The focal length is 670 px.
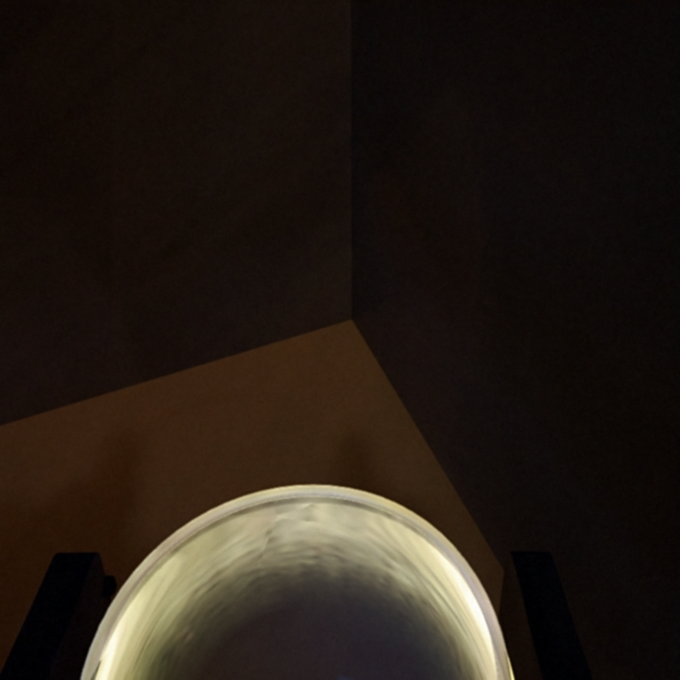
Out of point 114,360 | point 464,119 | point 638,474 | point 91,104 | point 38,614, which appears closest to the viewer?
point 38,614

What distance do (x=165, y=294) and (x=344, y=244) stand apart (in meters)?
0.075

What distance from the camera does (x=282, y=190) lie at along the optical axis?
245mm

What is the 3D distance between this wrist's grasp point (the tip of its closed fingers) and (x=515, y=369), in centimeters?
7.7

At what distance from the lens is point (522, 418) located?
181 mm

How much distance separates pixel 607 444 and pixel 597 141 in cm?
6.5

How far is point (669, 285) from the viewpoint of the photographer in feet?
0.382

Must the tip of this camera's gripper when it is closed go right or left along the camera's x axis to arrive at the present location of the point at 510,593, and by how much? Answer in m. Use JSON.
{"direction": "right", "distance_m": 0.037}

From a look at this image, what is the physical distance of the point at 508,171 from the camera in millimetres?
153

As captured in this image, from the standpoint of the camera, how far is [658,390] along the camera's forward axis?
0.417ft

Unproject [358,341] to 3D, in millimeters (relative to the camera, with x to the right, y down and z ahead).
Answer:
(8, 1, 298)

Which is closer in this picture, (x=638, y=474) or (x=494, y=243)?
(x=638, y=474)

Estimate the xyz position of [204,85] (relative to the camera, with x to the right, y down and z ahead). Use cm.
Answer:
(-4.2, -7.9, 20.7)

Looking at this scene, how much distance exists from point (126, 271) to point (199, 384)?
2.44 inches

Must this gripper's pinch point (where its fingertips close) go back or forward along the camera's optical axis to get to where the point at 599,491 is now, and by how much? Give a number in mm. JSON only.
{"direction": "forward", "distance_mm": 23}

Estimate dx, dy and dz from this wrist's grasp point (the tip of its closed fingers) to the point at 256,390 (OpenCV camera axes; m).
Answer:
(-0.028, -0.021, 0.147)

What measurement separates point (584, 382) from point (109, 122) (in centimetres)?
15.6

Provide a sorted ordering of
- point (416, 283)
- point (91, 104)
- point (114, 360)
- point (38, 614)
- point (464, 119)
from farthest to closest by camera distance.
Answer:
point (114, 360) > point (416, 283) > point (91, 104) > point (464, 119) > point (38, 614)

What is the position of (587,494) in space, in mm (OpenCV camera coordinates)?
(60, 37, 161)

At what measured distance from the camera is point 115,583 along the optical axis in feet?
0.410

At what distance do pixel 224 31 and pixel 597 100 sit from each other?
12.2 cm

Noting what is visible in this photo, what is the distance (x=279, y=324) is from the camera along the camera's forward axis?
0.291 metres

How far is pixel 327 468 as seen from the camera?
0.253 metres

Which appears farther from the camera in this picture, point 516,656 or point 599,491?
point 599,491

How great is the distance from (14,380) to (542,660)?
0.222 m

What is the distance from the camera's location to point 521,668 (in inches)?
4.42

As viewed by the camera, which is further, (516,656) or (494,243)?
(494,243)
